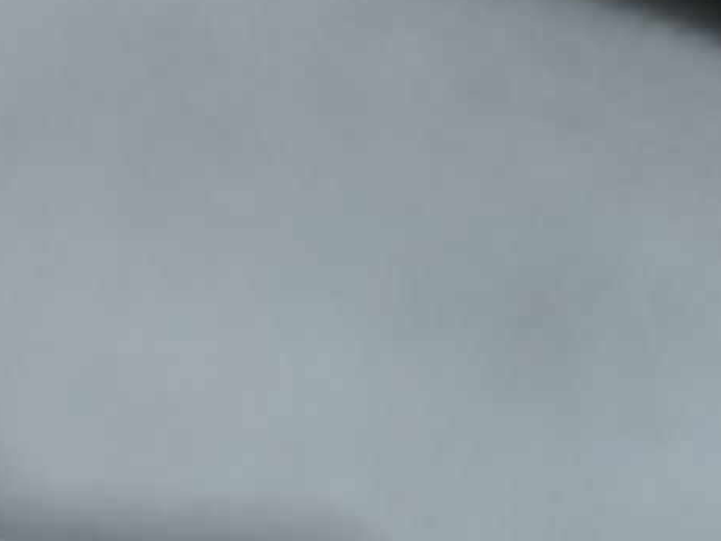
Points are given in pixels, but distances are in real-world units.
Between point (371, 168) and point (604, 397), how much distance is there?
9.4cm

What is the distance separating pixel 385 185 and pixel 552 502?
100 millimetres

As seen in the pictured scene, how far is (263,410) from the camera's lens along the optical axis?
0.176 metres

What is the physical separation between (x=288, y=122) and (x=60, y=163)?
0.074 m

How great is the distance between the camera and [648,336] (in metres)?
0.180

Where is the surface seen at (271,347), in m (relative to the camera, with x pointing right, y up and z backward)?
(-0.022, -0.018, -0.186)

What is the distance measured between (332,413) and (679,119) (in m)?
0.145

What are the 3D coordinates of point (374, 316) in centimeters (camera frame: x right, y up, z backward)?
(0.3, -1.1, -18.9)

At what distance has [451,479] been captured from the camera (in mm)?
162

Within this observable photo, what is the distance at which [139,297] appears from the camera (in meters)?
0.198

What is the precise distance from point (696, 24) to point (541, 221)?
12.4 centimetres

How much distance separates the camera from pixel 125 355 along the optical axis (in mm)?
188

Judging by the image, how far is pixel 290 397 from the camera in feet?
0.581

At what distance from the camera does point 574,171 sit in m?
0.215

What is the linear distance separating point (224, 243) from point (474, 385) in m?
0.078

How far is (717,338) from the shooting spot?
0.178 meters

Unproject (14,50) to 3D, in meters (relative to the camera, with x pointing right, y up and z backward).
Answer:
(-0.137, 0.086, -0.275)

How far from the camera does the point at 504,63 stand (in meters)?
0.248
